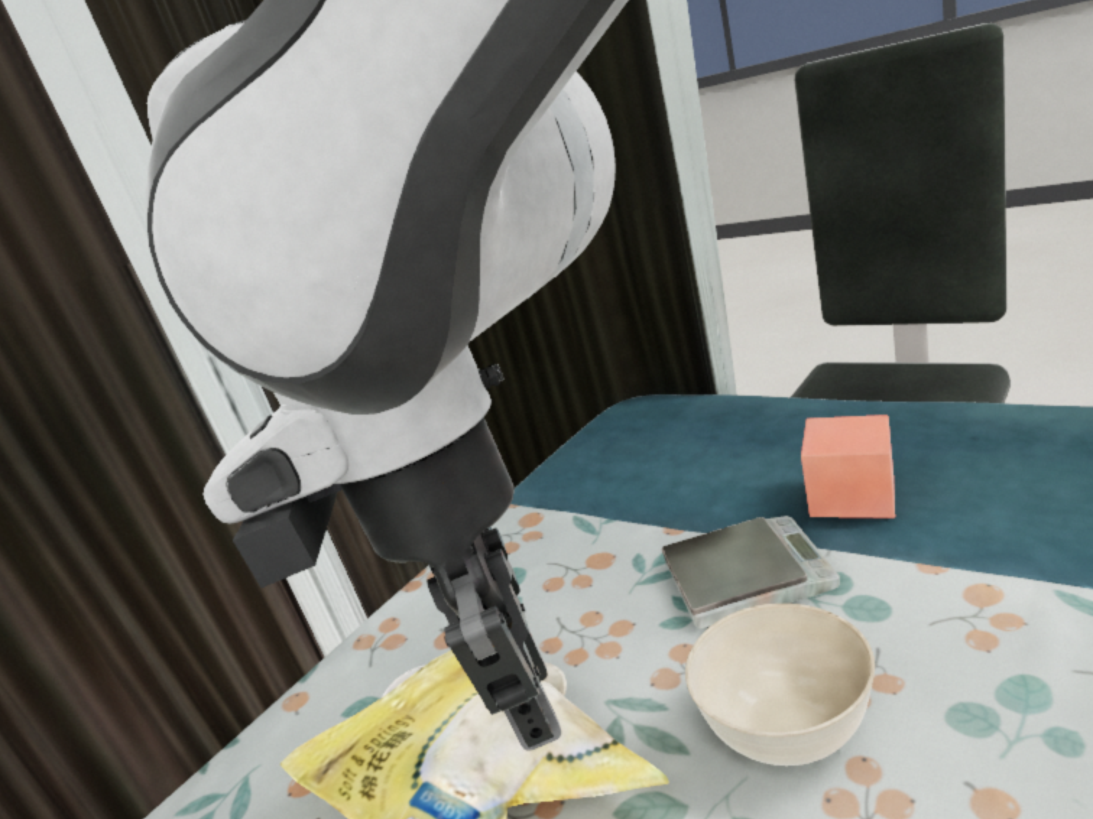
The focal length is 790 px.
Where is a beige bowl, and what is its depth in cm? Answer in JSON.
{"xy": [810, 662], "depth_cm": 55.1}
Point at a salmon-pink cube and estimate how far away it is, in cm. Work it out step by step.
Position in the image: (862, 470)
Opposite edges: (845, 417), (849, 517)
Apparent size = √((849 − 845)² + (517 − 417)²) = 100 px
True size ≈ 9.4 cm
Distance from the camera = focal length × true size / apparent size = 790 × 9.4 / 100 = 74.3 cm
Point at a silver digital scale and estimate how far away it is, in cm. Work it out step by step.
Position in the image: (766, 545)
Opposite edges: (678, 588), (816, 547)
Apparent size = √((816 − 678)² + (588 − 547)²) = 144 px
True size ≈ 12.6 cm
Distance from the camera = focal length × true size / apparent size = 790 × 12.6 / 144 = 69.1 cm
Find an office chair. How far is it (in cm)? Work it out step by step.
Position in the image: (881, 202)
Opposite edges: (809, 213), (1005, 213)
Apparent size = 1005 − 809 = 196 px
True size ≈ 33.3 cm
Distance from the camera = focal length × true size / apparent size = 790 × 33.3 / 196 = 134.2 cm
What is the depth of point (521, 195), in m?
0.236
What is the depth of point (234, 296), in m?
0.200
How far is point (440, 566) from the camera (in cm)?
36.2
